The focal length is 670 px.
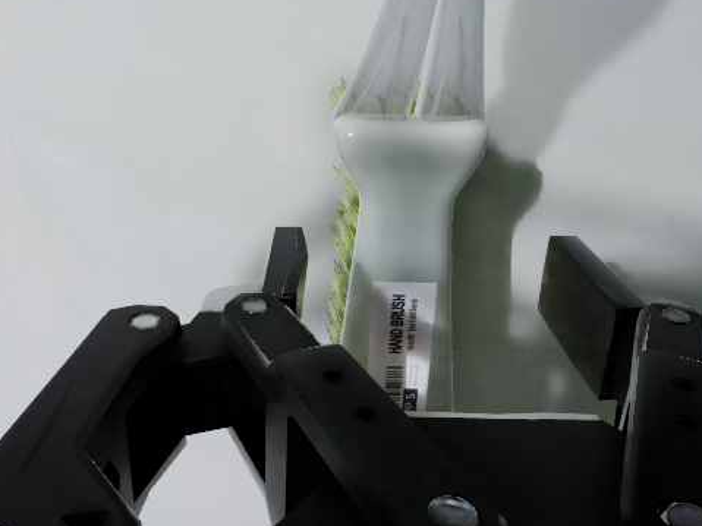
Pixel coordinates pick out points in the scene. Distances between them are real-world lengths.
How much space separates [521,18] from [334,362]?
5.56 inches

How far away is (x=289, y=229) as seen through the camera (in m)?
0.159

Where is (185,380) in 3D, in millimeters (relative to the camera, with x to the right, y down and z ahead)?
(-28, 20, 115)

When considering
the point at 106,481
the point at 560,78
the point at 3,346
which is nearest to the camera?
the point at 106,481

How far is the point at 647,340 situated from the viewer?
116 millimetres

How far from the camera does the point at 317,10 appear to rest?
193mm

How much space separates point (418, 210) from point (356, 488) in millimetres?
93

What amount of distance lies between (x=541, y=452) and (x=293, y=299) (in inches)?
2.12

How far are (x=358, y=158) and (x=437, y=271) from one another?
36 millimetres

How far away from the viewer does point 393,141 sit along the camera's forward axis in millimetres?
157

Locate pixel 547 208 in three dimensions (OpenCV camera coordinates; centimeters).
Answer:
(6.4, -1.8, 22.2)

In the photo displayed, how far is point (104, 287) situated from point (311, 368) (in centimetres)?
14.9

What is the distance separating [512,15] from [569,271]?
3.37 inches

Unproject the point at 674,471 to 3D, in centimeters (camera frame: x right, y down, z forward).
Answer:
(3.8, 2.4, 8.3)

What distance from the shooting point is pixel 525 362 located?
0.245 metres

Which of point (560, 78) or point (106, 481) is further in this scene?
point (560, 78)

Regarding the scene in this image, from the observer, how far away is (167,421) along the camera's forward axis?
0.117 metres

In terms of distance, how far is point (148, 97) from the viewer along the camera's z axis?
200 mm

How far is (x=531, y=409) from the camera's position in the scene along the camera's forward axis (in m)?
0.253

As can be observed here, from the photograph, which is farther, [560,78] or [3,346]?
[3,346]

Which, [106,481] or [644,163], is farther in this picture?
[644,163]

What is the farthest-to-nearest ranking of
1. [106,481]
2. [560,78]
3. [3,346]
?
[3,346]
[560,78]
[106,481]

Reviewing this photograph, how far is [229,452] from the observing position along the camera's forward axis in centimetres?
25.4
